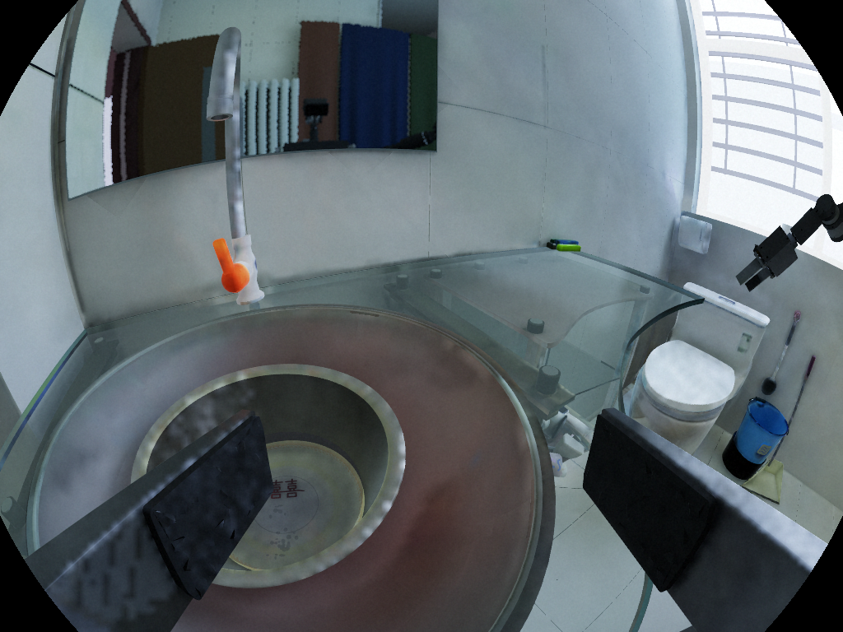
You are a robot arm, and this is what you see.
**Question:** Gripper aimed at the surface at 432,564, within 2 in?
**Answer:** no

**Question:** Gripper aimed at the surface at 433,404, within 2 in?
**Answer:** no

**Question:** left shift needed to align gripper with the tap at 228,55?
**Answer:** yes

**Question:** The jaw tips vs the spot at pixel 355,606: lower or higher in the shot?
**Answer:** higher

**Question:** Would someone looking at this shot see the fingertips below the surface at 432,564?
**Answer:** no

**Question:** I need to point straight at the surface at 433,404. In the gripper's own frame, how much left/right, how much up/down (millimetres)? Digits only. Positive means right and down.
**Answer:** (9, 69)

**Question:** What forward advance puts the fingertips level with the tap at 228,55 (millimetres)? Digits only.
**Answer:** 100

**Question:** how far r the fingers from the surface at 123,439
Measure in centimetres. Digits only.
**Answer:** 33.0

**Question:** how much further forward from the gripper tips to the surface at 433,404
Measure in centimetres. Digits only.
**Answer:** 21.6

